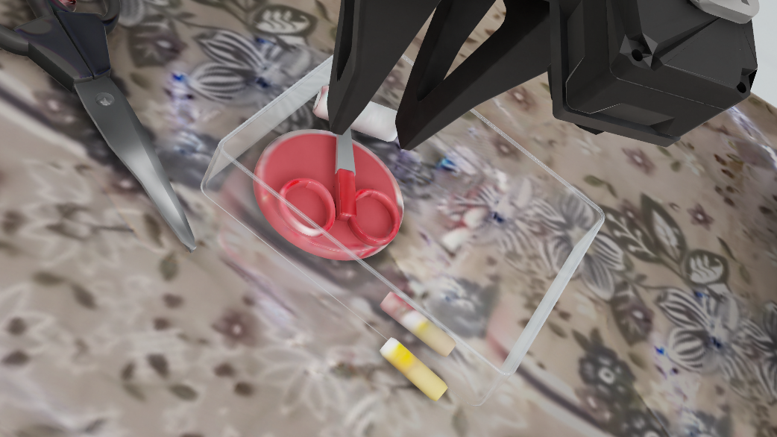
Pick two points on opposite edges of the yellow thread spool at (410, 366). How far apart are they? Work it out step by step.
Actual size ≈ 2.1 cm
Edges: (384, 343), (442, 394)
Size in the image = √((442 - 384)² + (394 - 343)²) = 77 px
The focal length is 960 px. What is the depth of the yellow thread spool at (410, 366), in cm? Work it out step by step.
Distance = focal length × actual size / size in the image = 960 × 2.1 / 77 = 26.2 cm
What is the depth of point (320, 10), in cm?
35.8
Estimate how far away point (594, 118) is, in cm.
16.3
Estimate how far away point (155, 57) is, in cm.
30.5
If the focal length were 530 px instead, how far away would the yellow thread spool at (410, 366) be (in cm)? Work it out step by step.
Distance = focal length × actual size / size in the image = 530 × 2.1 / 77 = 14.5 cm
